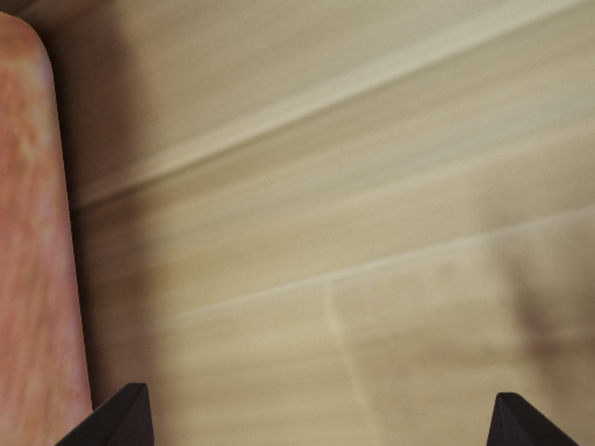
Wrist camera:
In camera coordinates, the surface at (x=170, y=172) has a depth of 27.6 cm.
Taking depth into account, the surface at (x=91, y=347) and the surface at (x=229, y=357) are 8.0 cm apart.
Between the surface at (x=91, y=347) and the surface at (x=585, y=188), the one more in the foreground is the surface at (x=585, y=188).
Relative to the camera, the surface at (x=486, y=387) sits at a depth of 23.3 cm.
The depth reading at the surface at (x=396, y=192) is 23.1 cm.
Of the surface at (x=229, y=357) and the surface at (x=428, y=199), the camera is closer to the surface at (x=428, y=199).
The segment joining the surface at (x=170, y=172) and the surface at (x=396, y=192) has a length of 9.5 cm.
